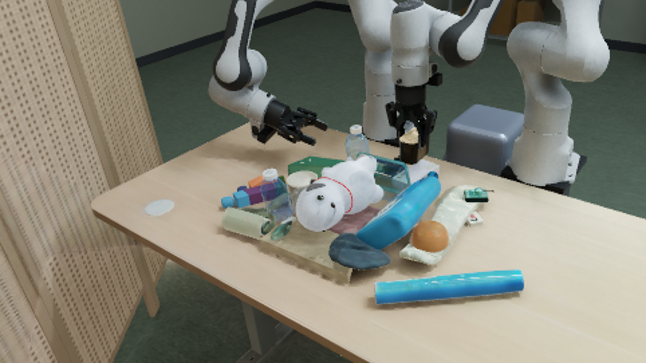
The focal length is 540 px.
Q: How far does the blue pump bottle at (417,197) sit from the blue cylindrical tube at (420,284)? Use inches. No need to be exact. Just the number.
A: 9
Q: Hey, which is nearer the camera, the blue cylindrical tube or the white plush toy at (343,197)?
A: blue cylindrical tube
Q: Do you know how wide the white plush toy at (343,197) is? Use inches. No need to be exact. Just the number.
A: 5
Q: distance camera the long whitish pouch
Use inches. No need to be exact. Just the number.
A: 51
